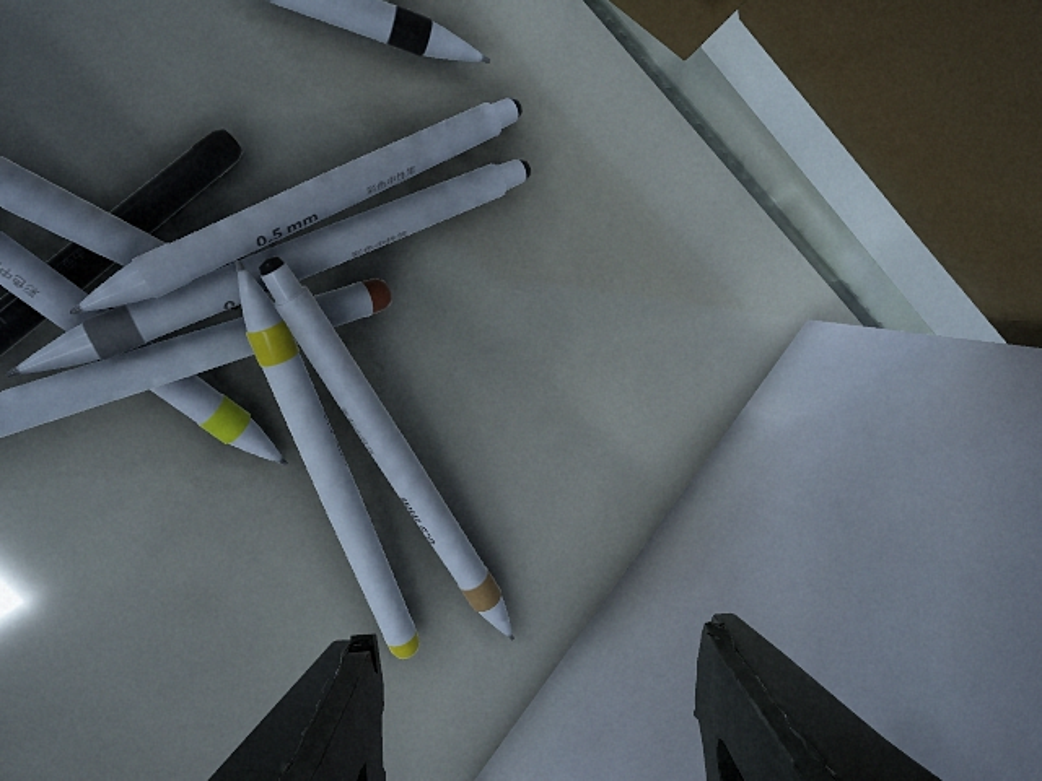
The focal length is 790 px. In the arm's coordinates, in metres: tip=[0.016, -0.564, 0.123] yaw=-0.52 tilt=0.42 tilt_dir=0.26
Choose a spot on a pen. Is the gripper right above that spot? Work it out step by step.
Pen: pixel (303, 306)
Where the gripper would land: (383, 437)
Error right in the image: about -0.018 m
Error up in the image: about 0.037 m
Image right, in the arm's axes = (cos(yaw), sin(yaw)) = (cos(-0.52), sin(-0.52)) = (0.868, -0.497)
Image up, in the arm's axes = (-sin(yaw), cos(yaw)) = (0.497, 0.868)
Move = error right * image right + error up * image up = -0.018 * (0.868, -0.497) + 0.037 * (0.497, 0.868) = (0.003, 0.041) m
New position = tip + move = (0.016, -0.564) + (0.003, 0.041) = (0.019, -0.523) m
Length of the move = sqrt(0.003^2 + 0.041^2) = 0.041 m
Lined up (within 0.02 m)? 0.041 >= 0.02, so no
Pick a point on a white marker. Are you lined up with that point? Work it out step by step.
White marker: pixel (350, 511)
Where the gripper would land: (383, 437)
Error right in the image: about -0.011 m
Error up in the image: about -0.020 m
Image right, in the arm's axes = (cos(yaw), sin(yaw)) = (cos(-0.52), sin(-0.52)) = (0.868, -0.497)
Image up, in the arm's axes = (-sin(yaw), cos(yaw)) = (0.497, 0.868)
Move = error right * image right + error up * image up = -0.011 * (0.868, -0.497) + (-0.020) * (0.497, 0.868) = (-0.019, -0.012) m
New position = tip + move = (0.016, -0.564) + (-0.019, -0.012) = (-0.003, -0.576) m
Length of the move = sqrt((-0.019)^2 + (-0.012)^2) = 0.022 m
Lined up (within 0.02 m)? 0.022 >= 0.02, so no
